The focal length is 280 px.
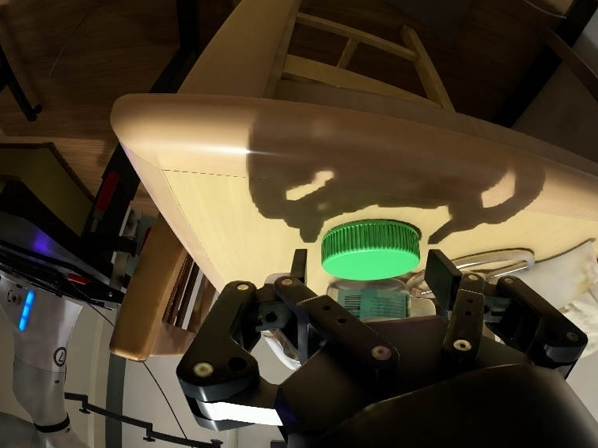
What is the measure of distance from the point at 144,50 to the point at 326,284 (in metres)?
1.019

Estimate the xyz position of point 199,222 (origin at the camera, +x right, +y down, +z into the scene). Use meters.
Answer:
(-0.060, 0.000, 0.164)

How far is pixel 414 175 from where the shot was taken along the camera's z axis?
11.2 centimetres

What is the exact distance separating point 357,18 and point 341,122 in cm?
80.7

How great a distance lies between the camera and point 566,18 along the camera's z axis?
437 millimetres

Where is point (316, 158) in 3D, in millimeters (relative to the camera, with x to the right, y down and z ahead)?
(7, -25, 108)

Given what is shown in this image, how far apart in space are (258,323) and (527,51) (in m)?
1.133

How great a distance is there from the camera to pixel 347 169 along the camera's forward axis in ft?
0.365

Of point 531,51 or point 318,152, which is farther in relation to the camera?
point 531,51

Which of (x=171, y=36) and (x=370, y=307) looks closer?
(x=370, y=307)

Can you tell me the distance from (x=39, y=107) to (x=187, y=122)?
1635mm

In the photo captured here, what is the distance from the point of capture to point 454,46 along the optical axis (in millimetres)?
687

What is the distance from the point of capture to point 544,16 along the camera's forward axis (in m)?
0.476

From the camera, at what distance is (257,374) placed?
0.073 meters

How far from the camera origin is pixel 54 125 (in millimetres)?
1084

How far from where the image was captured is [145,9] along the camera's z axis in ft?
2.072

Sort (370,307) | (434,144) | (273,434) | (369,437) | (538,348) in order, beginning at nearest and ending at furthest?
(369,437) < (538,348) < (434,144) < (370,307) < (273,434)
